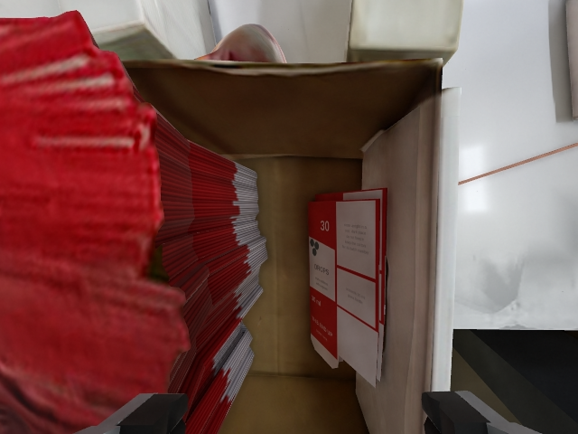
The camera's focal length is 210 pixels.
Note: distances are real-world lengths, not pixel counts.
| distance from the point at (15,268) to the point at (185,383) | 0.10 m |
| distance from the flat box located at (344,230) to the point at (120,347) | 0.17 m |
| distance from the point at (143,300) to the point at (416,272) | 0.14 m |
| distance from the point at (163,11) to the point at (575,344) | 0.76 m |
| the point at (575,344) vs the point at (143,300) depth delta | 0.24 m |
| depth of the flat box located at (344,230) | 0.20 m |
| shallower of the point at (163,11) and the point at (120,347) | the point at (120,347) |
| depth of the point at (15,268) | 0.12 m |
